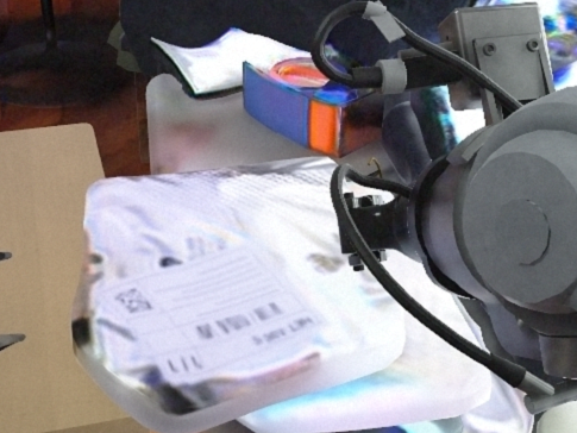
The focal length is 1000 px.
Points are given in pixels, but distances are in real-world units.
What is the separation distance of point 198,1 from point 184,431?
0.791 metres

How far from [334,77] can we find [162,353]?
19.8 cm

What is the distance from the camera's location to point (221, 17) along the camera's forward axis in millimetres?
1195

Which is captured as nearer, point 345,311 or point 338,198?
point 338,198

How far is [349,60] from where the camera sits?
1.175 metres

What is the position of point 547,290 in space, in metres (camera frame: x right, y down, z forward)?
(0.087, 0.025, 0.338)

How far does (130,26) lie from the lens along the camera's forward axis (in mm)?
1265

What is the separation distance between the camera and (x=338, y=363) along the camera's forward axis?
54.8cm

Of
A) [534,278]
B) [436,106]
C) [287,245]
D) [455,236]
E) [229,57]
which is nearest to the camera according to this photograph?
[534,278]

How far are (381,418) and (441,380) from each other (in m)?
0.042

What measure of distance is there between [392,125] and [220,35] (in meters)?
0.272

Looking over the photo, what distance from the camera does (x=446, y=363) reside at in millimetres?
583

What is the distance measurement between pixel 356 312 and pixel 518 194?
0.239 metres

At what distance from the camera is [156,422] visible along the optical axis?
0.521 metres

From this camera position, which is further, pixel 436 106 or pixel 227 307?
pixel 436 106

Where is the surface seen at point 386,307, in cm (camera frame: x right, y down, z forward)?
(5.6, 5.2, 57.3)

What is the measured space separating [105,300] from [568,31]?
0.744 metres

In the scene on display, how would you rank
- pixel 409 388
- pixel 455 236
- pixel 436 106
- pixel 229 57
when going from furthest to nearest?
pixel 229 57
pixel 436 106
pixel 409 388
pixel 455 236

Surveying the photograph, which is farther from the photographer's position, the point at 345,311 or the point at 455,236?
the point at 345,311

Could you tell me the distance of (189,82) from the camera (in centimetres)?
115.6

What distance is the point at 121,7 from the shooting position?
1.263 meters

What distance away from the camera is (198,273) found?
0.604 meters

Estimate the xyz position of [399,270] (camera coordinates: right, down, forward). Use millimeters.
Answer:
(71, 35, 646)
